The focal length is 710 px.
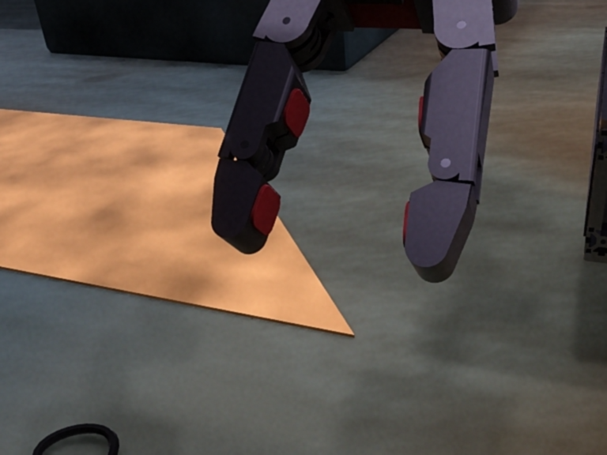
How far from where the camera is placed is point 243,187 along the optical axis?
46.4 cm

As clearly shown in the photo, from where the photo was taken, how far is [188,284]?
1289 millimetres

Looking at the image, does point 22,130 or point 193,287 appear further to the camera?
point 22,130

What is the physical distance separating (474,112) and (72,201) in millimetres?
1358

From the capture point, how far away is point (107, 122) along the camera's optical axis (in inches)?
81.58

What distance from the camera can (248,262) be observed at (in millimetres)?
1337

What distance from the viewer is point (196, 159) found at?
1.781m

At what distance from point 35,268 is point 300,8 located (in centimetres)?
106.0

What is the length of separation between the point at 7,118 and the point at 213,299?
4.198ft

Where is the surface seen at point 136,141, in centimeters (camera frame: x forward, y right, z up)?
(192.3, -45.2, 23.4)

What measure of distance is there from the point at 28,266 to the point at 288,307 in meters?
0.553

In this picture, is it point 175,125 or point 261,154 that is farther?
point 175,125

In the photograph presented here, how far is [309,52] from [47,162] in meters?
1.498

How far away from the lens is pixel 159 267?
4.428 feet

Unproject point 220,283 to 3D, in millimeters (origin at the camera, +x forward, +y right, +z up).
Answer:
(1285, -151, -101)

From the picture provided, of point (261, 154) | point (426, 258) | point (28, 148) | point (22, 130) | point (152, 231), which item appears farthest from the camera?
point (22, 130)

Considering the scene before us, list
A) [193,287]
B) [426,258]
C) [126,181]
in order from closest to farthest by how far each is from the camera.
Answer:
[426,258] → [193,287] → [126,181]

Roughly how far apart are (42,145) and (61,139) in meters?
0.055

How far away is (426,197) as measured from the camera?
42.3cm

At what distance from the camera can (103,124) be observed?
205.8cm

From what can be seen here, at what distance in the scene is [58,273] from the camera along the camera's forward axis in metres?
1.362

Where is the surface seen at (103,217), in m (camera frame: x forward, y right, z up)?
(1.548, -0.434, 0.022)

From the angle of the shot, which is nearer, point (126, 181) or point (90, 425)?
point (90, 425)
